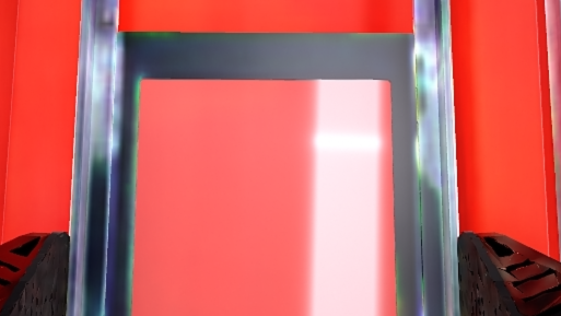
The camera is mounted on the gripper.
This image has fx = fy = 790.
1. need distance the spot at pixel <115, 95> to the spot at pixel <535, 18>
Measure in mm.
Roughly 80 millimeters.
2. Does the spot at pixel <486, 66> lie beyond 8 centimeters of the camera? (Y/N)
Y.
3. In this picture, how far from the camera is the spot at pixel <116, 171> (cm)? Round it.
I'd estimate 12 centimeters.
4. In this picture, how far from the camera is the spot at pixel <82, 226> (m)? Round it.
It's about 0.11 meters away.
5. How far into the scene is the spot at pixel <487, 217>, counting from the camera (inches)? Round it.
Around 6 inches.
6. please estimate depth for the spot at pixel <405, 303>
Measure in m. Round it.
Roughly 0.11 meters from the viewpoint.
